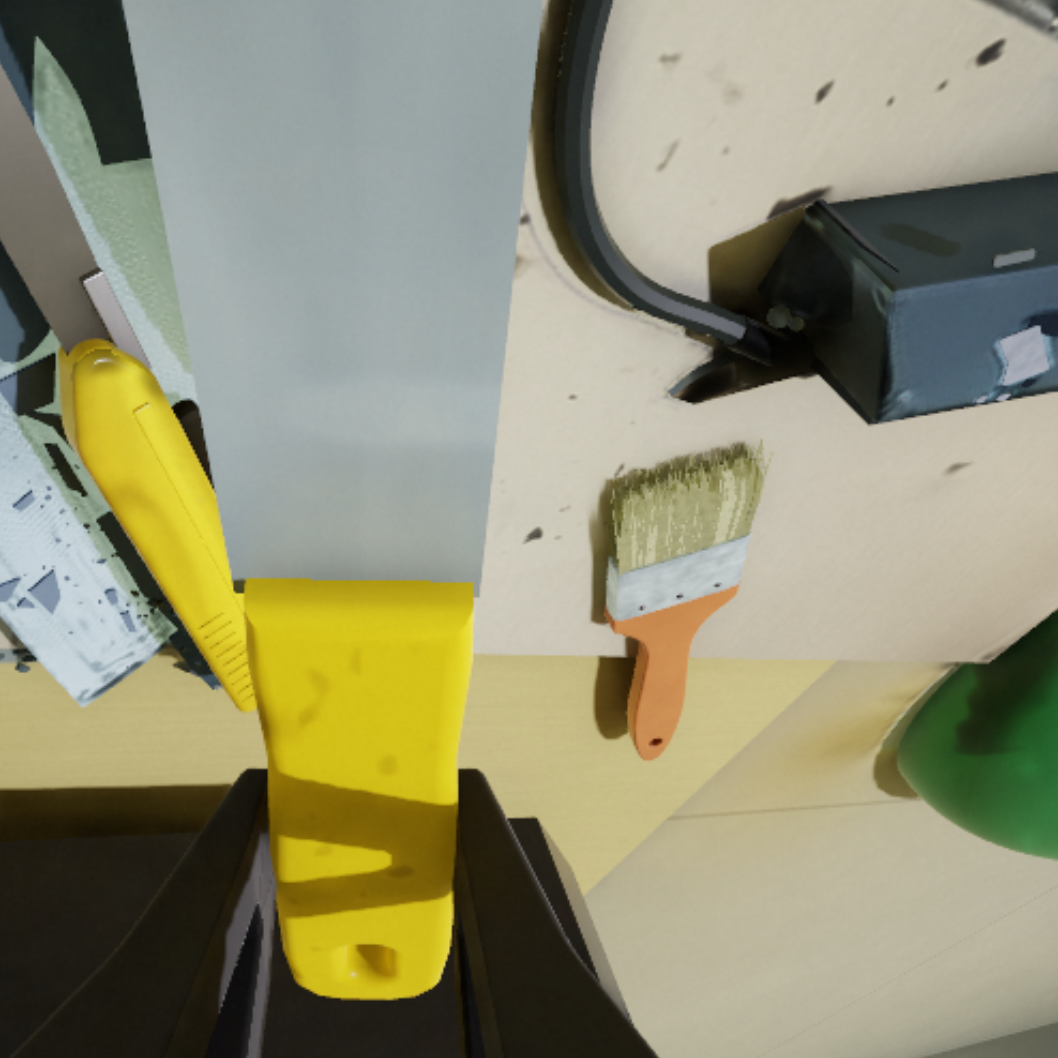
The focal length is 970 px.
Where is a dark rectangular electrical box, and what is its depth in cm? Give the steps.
Location: (966, 328)
Opposite edges: (939, 188), (967, 409)
Size in the image = √((967 - 939)² + (409 - 188)²) = 223 px
Physical size ≈ 6.3 cm
Depth = focal length · physical size / size in the image = 970 · 6.3 / 223 = 27.4 cm
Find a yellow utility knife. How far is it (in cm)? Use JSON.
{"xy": [99, 352], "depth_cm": 22.2}
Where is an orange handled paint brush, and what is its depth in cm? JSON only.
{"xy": [662, 536], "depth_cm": 35.3}
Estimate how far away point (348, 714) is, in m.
0.087
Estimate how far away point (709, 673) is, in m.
0.489
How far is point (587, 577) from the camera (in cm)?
37.8
